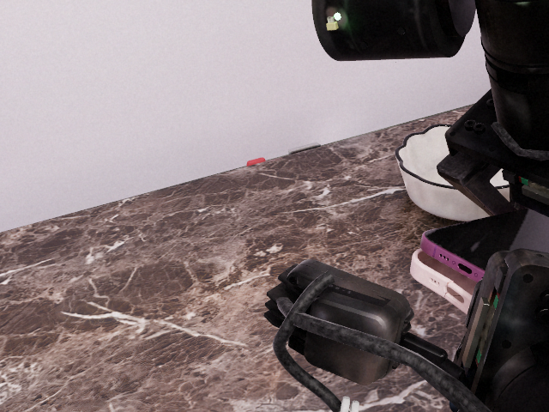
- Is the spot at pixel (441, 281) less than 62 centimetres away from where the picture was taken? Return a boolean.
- True
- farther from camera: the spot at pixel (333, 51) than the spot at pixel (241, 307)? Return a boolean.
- False
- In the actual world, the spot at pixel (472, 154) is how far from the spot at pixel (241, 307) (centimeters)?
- Approximately 25.7 centimetres.
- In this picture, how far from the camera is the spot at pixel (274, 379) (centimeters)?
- Approximately 45.9 centimetres.
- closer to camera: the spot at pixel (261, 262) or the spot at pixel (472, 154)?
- The spot at pixel (472, 154).
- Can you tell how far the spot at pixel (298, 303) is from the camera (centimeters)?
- Approximately 23.3 centimetres.
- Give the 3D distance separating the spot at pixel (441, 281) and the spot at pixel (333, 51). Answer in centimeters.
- Approximately 13.0 centimetres.
